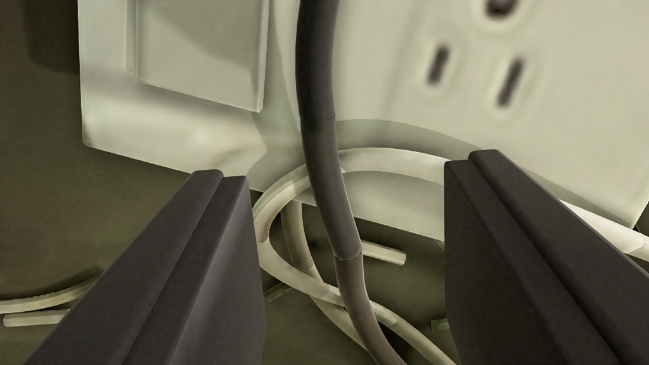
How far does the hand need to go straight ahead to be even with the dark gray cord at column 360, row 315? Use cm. 5.5 centimetres
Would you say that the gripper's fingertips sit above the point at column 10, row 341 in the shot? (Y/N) Y
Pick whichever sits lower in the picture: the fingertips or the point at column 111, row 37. the fingertips
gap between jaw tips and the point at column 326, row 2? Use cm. 3.9 centimetres
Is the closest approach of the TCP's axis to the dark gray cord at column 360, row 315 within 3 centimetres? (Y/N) N
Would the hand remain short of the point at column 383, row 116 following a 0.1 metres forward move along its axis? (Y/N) N
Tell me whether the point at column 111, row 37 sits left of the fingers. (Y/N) Y
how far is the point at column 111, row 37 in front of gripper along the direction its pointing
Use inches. 1.9 inches
